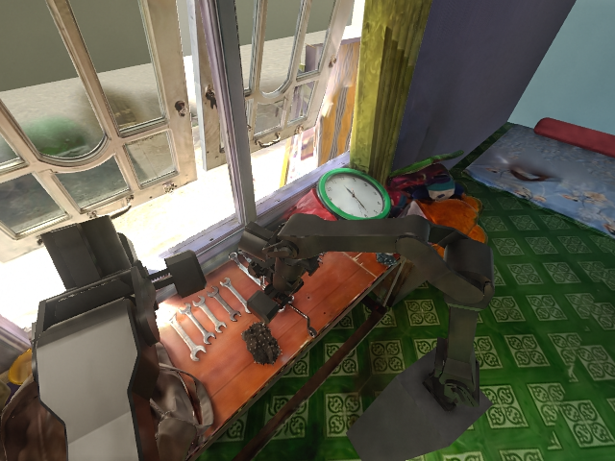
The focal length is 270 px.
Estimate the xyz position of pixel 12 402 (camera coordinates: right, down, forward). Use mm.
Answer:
(-513, 300, 439)

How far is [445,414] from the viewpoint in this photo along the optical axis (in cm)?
57.6

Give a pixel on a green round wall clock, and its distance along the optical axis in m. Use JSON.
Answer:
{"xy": [337, 198], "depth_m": 0.970}

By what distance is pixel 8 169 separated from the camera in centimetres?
51.6

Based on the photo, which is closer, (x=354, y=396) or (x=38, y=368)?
(x=38, y=368)

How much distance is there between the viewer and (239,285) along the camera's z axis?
752 mm

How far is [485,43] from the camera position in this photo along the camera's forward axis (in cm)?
160.0

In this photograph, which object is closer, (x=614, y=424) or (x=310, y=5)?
(x=310, y=5)

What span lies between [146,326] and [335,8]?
102.6cm

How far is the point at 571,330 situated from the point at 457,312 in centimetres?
164.4

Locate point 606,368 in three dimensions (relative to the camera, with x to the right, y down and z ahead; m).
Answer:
(1.403, 0.652, 1.389)

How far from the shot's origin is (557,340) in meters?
1.473

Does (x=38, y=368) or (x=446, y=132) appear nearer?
(x=38, y=368)

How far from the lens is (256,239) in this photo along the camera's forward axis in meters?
0.504

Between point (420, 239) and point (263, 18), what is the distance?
0.704 meters

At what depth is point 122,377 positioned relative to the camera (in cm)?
17.5

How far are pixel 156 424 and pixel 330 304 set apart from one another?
44.4 cm

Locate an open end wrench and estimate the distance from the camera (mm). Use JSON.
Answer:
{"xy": [191, 345], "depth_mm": 623}

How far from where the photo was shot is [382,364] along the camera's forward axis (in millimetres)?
1330
